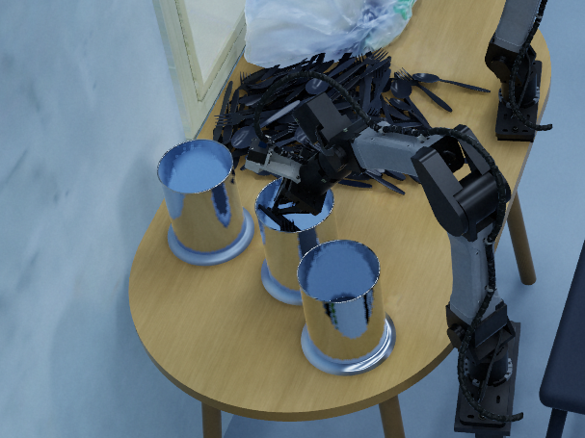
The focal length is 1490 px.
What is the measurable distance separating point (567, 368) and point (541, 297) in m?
0.712

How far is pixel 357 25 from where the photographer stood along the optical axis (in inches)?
109.68

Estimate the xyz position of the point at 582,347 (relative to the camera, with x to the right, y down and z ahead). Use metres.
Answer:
(0.522, 0.231, 2.684)

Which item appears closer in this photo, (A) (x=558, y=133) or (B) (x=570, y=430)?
(B) (x=570, y=430)

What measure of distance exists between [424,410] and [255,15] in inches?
38.16

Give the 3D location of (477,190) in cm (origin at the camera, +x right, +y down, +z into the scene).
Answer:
(25.0, -3.9, 201.4)

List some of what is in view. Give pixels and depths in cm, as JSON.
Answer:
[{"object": "silver metal container", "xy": [199, 226], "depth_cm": 249.6}]

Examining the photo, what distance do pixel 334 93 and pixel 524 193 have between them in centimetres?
99.8

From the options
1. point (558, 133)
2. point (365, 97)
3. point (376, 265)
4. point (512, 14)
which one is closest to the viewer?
point (376, 265)

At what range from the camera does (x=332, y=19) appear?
2749 millimetres

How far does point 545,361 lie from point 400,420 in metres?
0.768

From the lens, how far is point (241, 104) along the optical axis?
9.162 ft

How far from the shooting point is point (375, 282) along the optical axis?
225.7 cm

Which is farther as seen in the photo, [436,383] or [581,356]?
[436,383]

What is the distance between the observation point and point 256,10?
2.739m

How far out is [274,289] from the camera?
247.9 centimetres

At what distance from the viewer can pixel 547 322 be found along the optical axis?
331.1 centimetres

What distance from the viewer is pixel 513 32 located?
2560 millimetres
